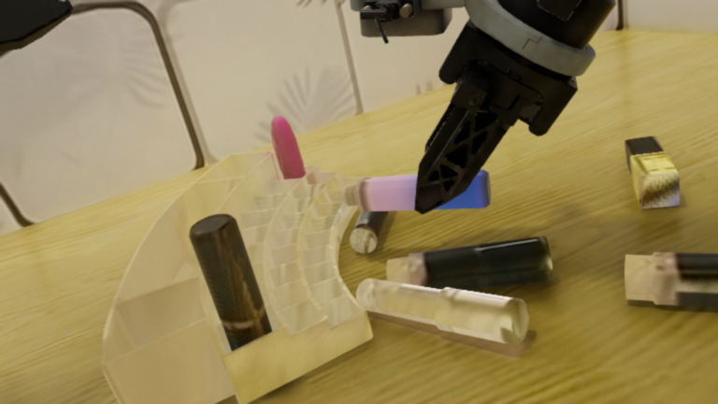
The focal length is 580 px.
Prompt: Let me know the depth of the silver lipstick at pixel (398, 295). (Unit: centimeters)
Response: The camera is 29.4 cm from the silver lipstick at pixel (398, 295).

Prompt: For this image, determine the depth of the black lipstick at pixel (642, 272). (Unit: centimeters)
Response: Looks like 26.4 cm.

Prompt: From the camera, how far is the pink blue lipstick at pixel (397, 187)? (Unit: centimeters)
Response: Roughly 33.5 cm from the viewpoint.

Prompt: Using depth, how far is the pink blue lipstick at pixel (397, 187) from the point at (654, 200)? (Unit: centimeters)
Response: About 15.1 cm, straight-line.

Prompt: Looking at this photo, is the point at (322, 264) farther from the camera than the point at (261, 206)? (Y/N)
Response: N.

